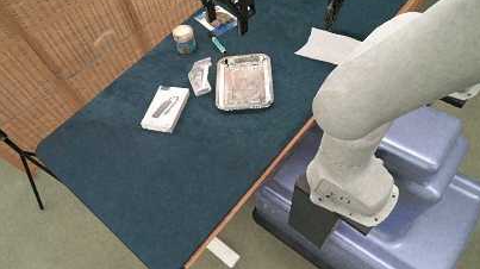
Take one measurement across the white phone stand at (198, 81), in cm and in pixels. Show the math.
Actual span ≈ 11.6 cm
Opposite edges: (198, 96), (200, 59)
Span in the image = √((200 − 198)² + (96 − 59)²) = 37 px
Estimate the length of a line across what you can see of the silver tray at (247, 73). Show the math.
Actual span ≈ 18.9 cm
Opposite edges: (215, 84), (272, 80)
Span in the image = √((272 − 215)² + (84 − 80)²) = 57 px
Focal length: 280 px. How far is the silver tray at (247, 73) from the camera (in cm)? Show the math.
Depth = focal length × actual span / span in the image = 280 × 18.9 / 57 = 92.8 cm
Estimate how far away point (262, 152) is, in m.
0.811
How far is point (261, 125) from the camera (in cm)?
86.1
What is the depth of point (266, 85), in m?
0.937
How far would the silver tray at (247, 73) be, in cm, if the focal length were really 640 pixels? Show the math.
Depth = focal length × actual span / span in the image = 640 × 18.9 / 57 = 212.2 cm
